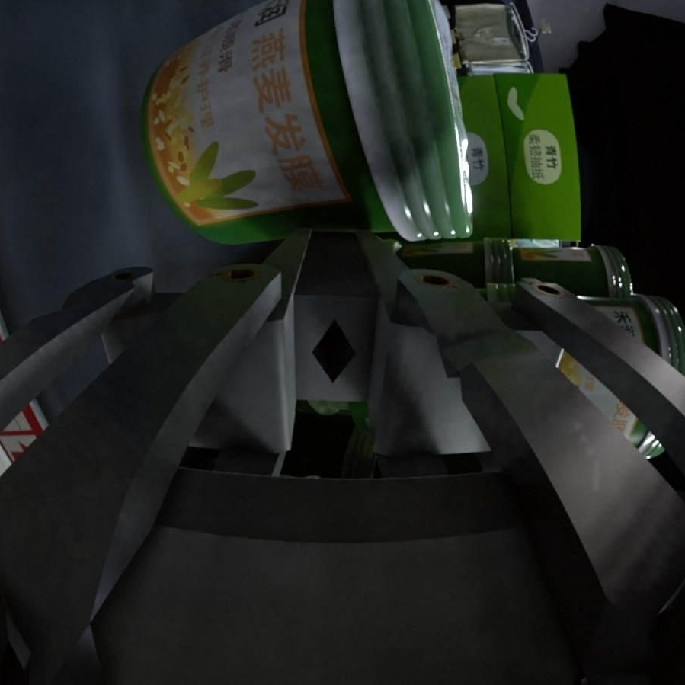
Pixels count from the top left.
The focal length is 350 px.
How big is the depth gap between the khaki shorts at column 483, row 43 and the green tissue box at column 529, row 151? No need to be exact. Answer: 31 inches
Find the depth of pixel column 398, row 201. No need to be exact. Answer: 3 inches
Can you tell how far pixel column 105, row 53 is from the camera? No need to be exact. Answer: 4 inches
